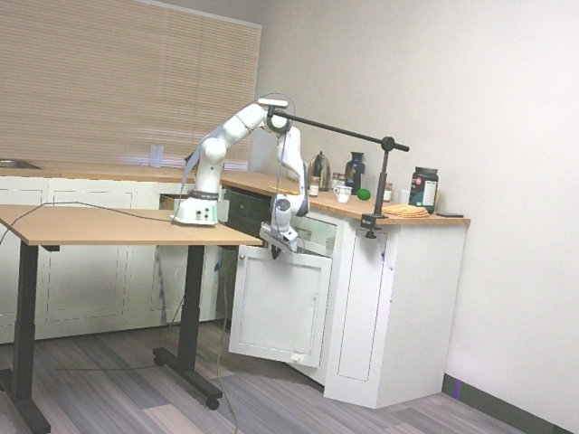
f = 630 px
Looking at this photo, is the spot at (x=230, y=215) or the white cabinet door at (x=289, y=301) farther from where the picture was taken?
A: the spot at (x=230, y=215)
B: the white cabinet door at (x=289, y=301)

A

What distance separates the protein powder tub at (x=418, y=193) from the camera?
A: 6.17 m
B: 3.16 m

B

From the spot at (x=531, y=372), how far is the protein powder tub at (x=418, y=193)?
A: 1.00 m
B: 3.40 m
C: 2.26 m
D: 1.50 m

A

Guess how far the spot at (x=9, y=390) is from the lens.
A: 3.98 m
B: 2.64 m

B

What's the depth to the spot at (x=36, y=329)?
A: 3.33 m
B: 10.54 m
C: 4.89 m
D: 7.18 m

A

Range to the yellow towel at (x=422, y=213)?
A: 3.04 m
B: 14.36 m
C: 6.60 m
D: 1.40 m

A

